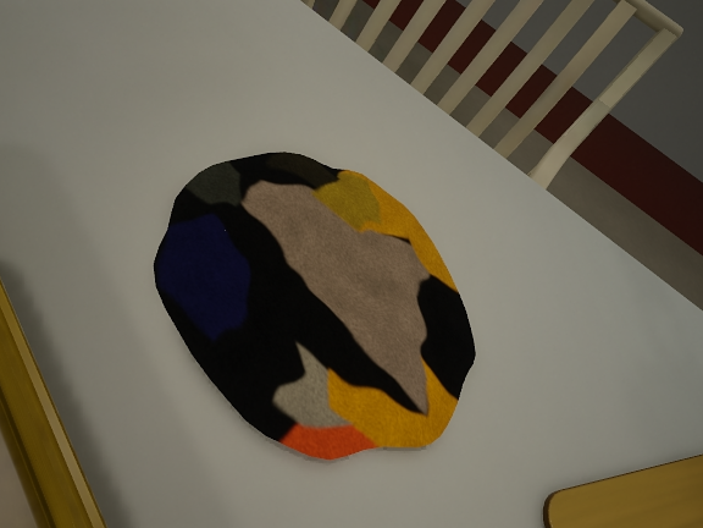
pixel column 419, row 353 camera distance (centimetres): 24.1
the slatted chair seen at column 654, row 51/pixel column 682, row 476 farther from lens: slatted chair seen at column 654, row 51
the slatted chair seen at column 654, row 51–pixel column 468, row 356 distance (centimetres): 66.4
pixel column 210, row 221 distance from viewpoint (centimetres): 23.2
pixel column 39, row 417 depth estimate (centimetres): 8.3
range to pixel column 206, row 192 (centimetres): 24.5
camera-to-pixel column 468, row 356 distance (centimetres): 25.8
